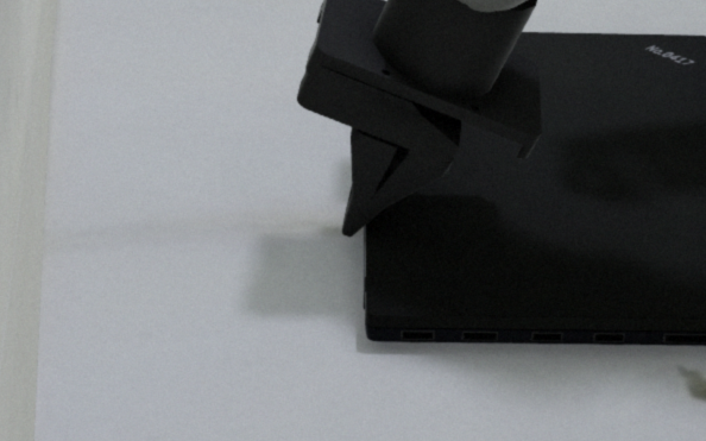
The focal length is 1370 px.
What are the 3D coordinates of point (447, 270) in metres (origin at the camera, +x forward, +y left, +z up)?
(0.598, -0.041, -0.022)

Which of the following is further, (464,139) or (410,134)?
(464,139)

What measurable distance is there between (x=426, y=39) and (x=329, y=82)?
0.043 meters

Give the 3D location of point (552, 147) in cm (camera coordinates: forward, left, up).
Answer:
(70.0, -10.2, 3.7)

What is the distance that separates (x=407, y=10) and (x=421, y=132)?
0.053 meters

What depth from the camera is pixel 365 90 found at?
1.855 ft

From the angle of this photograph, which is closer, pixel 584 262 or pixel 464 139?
pixel 584 262

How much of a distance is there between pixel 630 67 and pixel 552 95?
0.215 ft

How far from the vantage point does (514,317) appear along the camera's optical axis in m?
0.568

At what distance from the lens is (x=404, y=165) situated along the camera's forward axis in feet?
1.920

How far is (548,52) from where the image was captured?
0.807 metres

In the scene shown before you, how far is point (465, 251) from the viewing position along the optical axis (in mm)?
612

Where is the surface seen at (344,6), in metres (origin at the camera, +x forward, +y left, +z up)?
(0.593, 0.004, 0.093)

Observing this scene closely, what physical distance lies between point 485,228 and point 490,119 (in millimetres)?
77

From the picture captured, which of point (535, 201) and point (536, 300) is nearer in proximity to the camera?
point (536, 300)

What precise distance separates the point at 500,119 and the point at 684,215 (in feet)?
0.409

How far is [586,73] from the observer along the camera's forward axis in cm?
78.3

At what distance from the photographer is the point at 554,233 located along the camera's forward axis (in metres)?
0.626

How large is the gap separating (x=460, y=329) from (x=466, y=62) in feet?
0.363

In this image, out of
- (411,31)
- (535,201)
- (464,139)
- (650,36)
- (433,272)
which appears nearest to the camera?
(411,31)

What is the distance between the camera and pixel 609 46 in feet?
2.679

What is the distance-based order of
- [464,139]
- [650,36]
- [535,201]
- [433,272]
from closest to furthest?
1. [433,272]
2. [535,201]
3. [464,139]
4. [650,36]

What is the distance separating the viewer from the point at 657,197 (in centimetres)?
65.6
